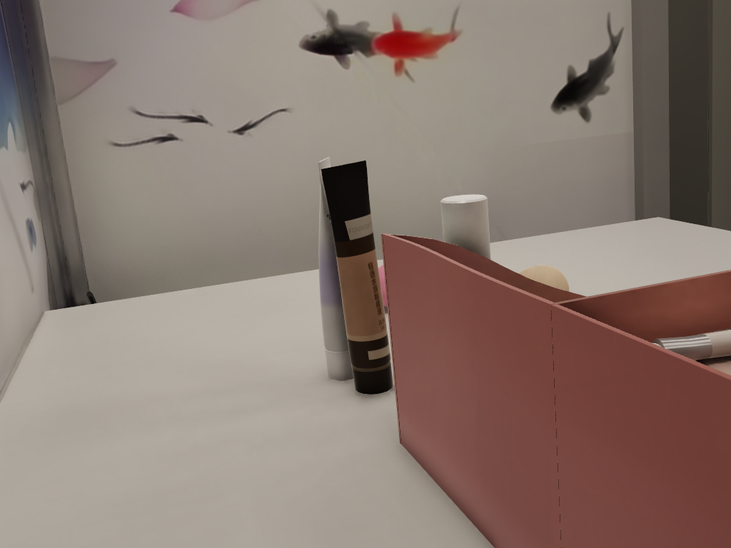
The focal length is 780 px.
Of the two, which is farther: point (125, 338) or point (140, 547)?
point (125, 338)

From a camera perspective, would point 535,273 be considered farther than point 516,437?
Yes

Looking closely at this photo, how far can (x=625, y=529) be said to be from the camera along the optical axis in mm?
217

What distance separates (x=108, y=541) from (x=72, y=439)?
130 millimetres

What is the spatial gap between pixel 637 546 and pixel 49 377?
18.49 inches

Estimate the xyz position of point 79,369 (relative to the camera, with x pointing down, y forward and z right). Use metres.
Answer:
(0.071, 0.582, -0.212)

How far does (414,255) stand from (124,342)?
14.56 inches

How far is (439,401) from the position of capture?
345 mm

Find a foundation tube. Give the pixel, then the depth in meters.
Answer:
(361, 337), 0.469 meters

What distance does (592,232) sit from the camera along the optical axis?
0.902 metres

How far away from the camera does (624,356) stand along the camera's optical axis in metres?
0.204

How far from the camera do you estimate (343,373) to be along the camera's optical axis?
1.657 feet

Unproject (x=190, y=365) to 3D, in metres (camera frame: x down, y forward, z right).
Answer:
(0.066, 0.567, -0.127)

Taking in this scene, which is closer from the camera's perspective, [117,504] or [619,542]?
[619,542]

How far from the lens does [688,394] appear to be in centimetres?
18.2

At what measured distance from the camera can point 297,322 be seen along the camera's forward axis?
0.653 metres

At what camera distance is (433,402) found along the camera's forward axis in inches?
13.86
